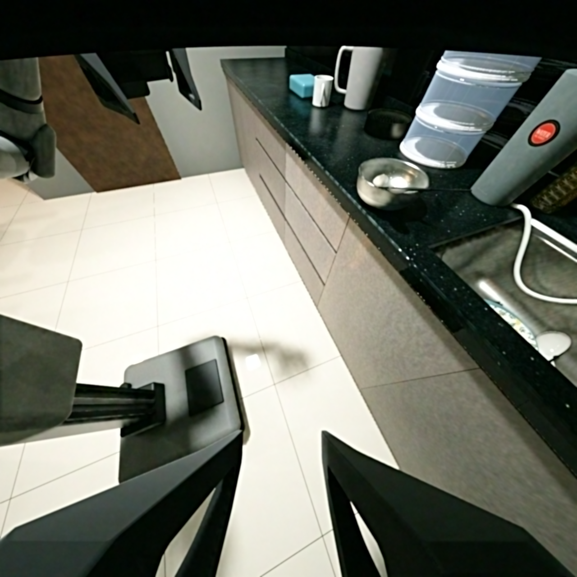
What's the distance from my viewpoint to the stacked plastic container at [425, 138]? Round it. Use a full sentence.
The scene depth at the stacked plastic container at [425, 138] is 0.63 m.
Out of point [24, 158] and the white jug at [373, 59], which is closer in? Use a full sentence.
Of point [24, 158] and the white jug at [373, 59], the one in front from the camera's view is point [24, 158].
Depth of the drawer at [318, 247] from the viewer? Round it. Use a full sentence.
The range from the camera to the drawer at [318, 247] is 0.92 m.
